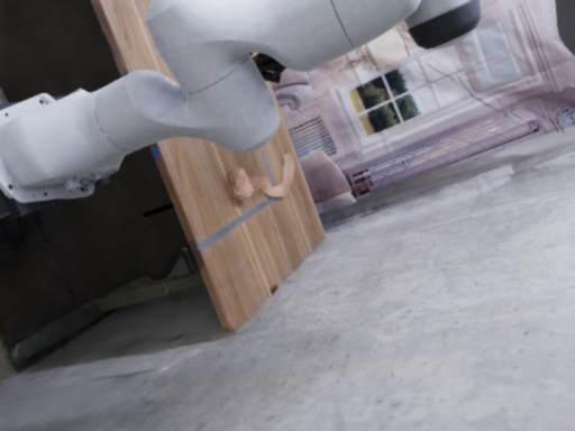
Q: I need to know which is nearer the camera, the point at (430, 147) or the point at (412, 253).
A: The point at (412, 253)
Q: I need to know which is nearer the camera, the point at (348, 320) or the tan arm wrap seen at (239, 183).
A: The point at (348, 320)
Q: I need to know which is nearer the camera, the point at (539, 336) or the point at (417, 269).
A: The point at (539, 336)
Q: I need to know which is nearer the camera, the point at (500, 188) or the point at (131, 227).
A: The point at (500, 188)
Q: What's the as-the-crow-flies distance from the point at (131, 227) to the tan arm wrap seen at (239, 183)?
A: 1.05 m
